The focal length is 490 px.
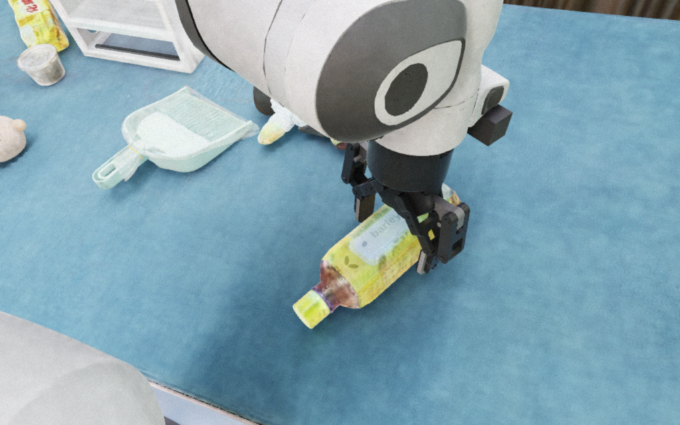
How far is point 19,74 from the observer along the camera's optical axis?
835mm

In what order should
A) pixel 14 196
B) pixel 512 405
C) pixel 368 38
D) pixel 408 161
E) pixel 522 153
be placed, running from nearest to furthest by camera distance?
1. pixel 368 38
2. pixel 408 161
3. pixel 512 405
4. pixel 522 153
5. pixel 14 196

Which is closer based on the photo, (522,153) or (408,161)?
(408,161)

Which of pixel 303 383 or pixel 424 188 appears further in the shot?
pixel 303 383

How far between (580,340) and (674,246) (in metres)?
0.16

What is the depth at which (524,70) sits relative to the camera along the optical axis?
0.71m

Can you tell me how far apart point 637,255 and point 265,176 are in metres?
0.44

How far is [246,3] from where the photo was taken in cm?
28.2

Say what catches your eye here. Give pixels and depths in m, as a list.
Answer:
- round container (56,73): 0.800 m

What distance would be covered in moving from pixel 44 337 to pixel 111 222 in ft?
1.74

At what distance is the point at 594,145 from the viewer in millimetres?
624

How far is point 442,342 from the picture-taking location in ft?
1.64

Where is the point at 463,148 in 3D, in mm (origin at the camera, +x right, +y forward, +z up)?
(160, 643, 83)

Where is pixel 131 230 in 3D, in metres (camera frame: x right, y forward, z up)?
(-0.262, 0.621, -0.023)

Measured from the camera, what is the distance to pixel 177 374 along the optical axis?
0.51 metres

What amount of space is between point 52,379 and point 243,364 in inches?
15.80

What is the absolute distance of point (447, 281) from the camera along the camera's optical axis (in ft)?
1.76

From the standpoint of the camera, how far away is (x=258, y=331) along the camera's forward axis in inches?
20.73
